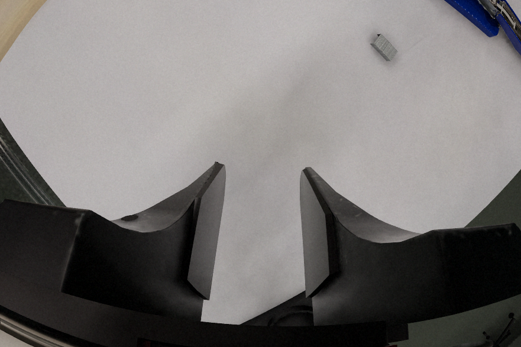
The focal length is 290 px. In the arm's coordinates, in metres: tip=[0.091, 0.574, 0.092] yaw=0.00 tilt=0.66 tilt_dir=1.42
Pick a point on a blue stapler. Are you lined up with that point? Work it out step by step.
Blue stapler: pixel (472, 4)
Where the gripper would land, going straight down: (248, 123)
Offset right in the image ≈ 0.235 m
Offset up in the image ≈ 0.146 m
Image right, in the arm's axes = (cos(yaw), sin(yaw)) = (cos(0.00), sin(0.00)) = (1.000, 0.000)
Image up, in the arm's axes = (-sin(yaw), cos(yaw)) = (0.000, 1.000)
Move = offset right × image right + offset up × image up = 0.235 × (1.000, 0.000) + 0.146 × (0.000, 1.000) = (0.235, 0.146) m
Goal = tip + move = (0.091, 0.574) + (0.235, 0.146) = (0.326, 0.720) m
Distance to move = √(0.235² + 0.146²) = 0.277 m
Lined up (within 0.02 m)? 0.277 ≥ 0.02, so no
